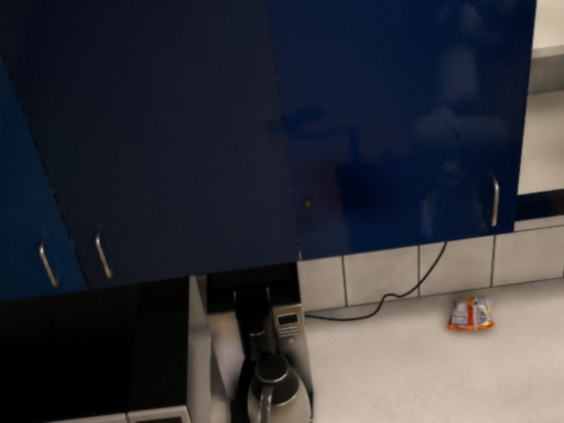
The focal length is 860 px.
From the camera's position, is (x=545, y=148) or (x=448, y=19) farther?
(x=545, y=148)

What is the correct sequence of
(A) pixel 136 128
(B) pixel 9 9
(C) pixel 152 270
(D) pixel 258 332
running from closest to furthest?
(B) pixel 9 9 < (A) pixel 136 128 < (C) pixel 152 270 < (D) pixel 258 332

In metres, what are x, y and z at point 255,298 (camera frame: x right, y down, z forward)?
(-0.061, 0.196, 1.957)

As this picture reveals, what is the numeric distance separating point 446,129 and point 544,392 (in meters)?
0.891

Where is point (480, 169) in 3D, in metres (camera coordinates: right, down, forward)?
(0.372, -0.078, 1.621)

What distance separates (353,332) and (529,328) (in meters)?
0.460

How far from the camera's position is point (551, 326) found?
7.437 ft

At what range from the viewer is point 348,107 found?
150.1 cm

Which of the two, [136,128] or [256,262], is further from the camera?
[256,262]

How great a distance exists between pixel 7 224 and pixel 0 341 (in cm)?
48.3

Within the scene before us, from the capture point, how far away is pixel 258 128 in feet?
4.974

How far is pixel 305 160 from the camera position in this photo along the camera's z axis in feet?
5.150

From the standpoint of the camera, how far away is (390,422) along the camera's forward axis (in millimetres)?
2101

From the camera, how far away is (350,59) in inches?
56.59

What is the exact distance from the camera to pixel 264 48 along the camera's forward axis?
1.411 metres

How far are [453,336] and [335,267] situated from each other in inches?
14.19

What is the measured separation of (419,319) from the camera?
7.648ft
